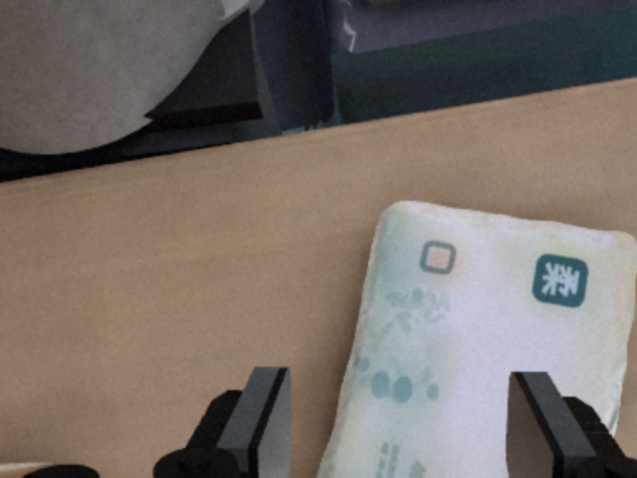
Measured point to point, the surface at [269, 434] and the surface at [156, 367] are 7.8 in apart.
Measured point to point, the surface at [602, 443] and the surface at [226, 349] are 8.3 in apart.
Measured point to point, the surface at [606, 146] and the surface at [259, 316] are 6.7 in apart.
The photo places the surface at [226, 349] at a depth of 12.5 in.
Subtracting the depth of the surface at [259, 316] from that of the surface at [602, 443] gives -7.7 in.
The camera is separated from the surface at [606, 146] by 13.0 in.
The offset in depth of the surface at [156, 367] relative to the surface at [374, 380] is 2.0 in.
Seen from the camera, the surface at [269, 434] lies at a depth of 5.0 in.
